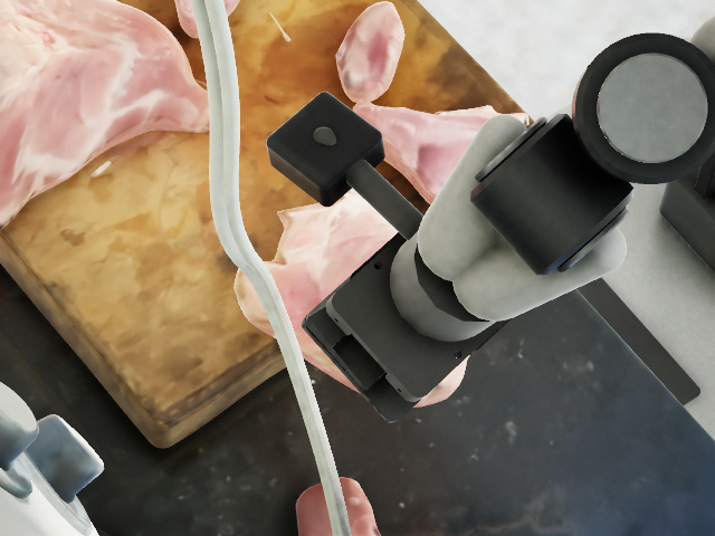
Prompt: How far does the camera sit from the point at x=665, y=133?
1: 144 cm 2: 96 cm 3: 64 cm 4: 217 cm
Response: 2

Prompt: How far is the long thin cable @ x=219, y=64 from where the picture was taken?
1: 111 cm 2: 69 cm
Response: 2

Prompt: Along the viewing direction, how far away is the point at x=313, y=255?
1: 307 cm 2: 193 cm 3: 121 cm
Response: 3

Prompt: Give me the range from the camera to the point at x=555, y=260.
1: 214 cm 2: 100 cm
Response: 2

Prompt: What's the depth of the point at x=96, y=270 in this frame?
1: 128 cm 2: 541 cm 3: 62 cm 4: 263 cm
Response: 1

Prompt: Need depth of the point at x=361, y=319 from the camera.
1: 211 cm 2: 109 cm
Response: 2

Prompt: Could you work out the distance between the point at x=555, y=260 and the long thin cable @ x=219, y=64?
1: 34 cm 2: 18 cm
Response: 1

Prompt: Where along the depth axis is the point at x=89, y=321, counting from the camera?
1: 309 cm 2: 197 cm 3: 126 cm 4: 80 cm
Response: 3

